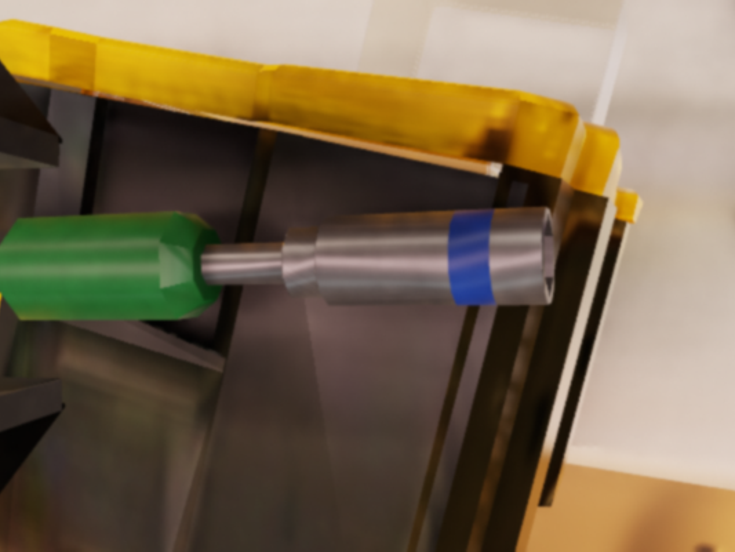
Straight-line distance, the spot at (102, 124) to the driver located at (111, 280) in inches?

I'd say 2.6 inches.

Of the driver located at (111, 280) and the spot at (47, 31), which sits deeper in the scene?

The spot at (47, 31) is the farther one.

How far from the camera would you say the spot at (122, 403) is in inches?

I'd say 8.4 inches.

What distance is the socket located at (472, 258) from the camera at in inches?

Looks like 6.1 inches.

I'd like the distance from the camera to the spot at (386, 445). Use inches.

Roughly 7.3 inches.

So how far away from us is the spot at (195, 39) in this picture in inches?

It's roughly 22.0 inches from the lens.

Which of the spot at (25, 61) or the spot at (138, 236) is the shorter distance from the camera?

The spot at (138, 236), by the look of it.

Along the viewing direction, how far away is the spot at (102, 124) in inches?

8.7 inches.

